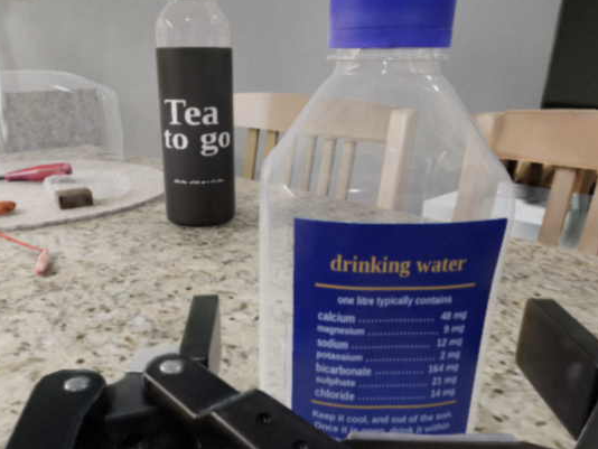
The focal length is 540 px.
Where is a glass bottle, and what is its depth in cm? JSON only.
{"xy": [201, 95], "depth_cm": 48.6}
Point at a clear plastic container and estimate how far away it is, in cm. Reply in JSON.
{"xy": [63, 125], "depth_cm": 77.0}
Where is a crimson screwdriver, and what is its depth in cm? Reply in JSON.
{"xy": [59, 170], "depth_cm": 69.4}
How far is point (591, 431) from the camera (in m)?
0.087
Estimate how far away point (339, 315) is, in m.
0.129
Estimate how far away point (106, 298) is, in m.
0.382
